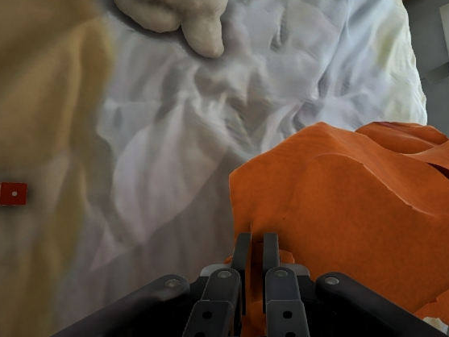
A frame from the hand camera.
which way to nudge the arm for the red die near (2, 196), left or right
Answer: left
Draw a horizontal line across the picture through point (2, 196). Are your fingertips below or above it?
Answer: below
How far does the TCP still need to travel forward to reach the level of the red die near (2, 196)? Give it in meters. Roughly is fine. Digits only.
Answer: 0.06
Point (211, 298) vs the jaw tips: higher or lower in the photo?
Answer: lower
